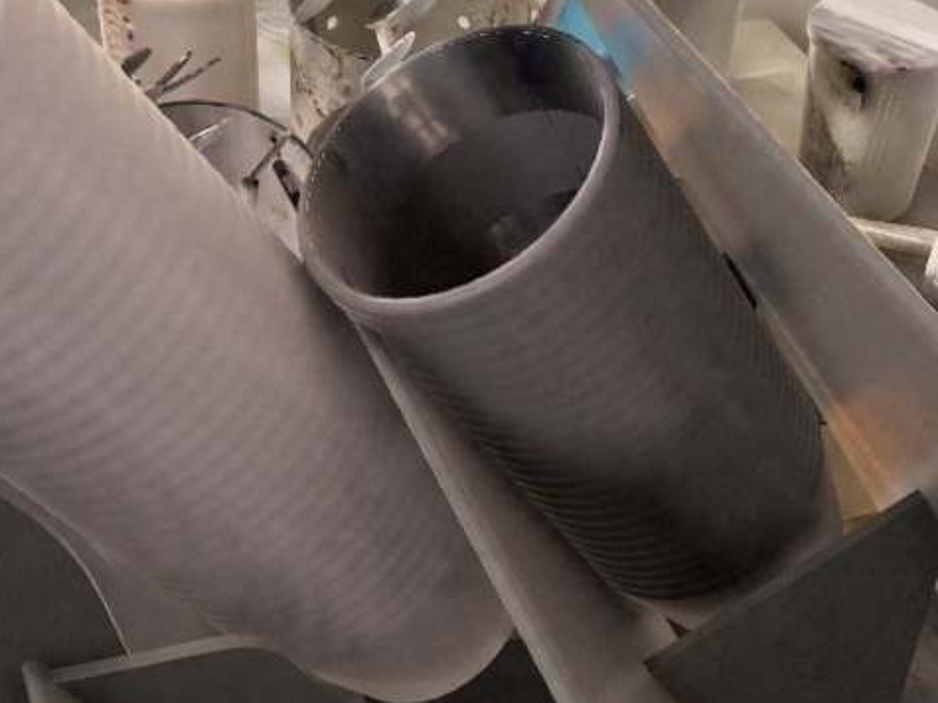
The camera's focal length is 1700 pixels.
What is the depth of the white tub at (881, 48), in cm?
70.9
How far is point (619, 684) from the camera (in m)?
0.384
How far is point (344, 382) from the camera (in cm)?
40.8
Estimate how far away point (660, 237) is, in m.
0.402
